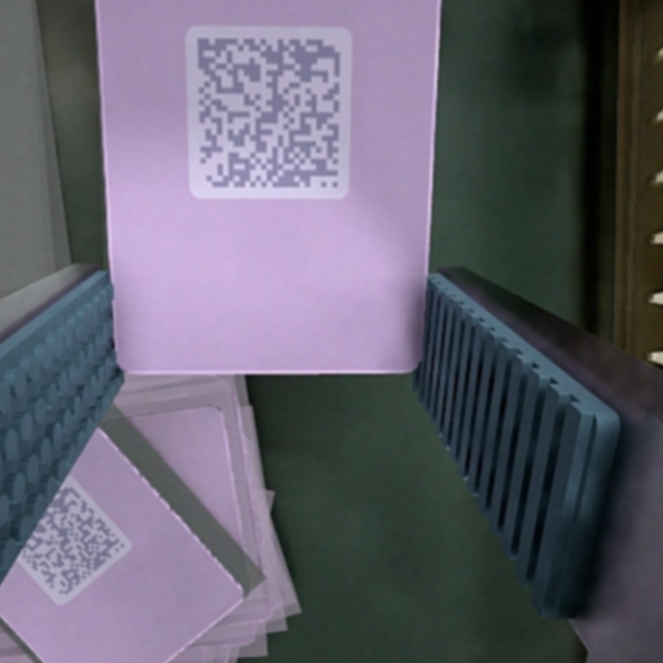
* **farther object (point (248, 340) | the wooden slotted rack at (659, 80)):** the wooden slotted rack at (659, 80)
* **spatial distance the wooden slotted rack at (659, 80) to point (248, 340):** 11.4 centimeters
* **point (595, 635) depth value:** 5.5 centimeters
